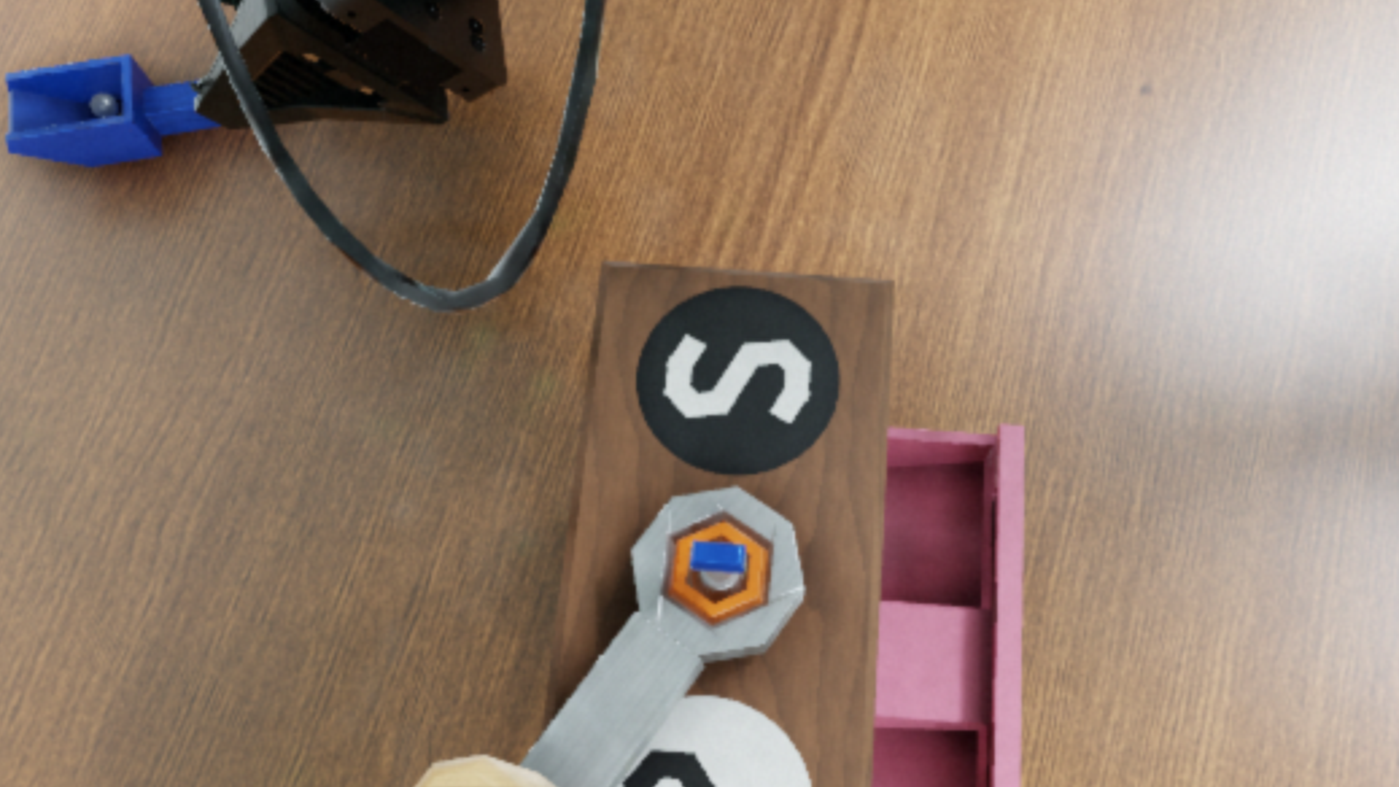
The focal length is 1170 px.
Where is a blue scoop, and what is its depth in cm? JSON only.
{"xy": [52, 125], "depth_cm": 42.3}
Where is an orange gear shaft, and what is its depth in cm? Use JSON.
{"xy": [753, 559], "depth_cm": 19.9}
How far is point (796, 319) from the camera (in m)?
0.222
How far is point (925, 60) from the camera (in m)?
0.440
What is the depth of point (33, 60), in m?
0.444
